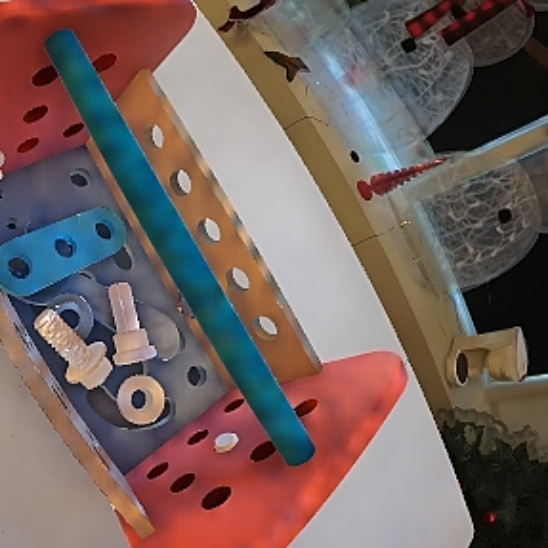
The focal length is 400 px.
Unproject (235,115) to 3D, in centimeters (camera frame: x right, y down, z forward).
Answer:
(-3.7, -16.7, 39.4)

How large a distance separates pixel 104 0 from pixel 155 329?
20.3 centimetres

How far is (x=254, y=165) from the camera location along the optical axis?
0.391m

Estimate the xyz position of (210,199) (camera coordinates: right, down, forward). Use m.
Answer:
(-0.036, -0.044, 0.227)

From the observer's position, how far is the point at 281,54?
3.659 ft

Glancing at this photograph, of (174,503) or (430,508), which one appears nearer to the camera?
(174,503)

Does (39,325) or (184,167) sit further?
(184,167)

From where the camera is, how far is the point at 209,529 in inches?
5.53

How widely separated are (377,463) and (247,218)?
302mm

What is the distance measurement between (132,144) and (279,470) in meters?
0.152

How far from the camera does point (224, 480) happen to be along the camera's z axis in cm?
17.5

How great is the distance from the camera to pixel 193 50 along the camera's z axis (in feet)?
1.253

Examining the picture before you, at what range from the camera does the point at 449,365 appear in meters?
1.291

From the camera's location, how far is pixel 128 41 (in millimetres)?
174

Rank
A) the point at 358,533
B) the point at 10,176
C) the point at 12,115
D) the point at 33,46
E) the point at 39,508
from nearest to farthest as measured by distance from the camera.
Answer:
1. the point at 33,46
2. the point at 12,115
3. the point at 39,508
4. the point at 10,176
5. the point at 358,533

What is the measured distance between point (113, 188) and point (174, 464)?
195 millimetres

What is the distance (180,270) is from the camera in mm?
147
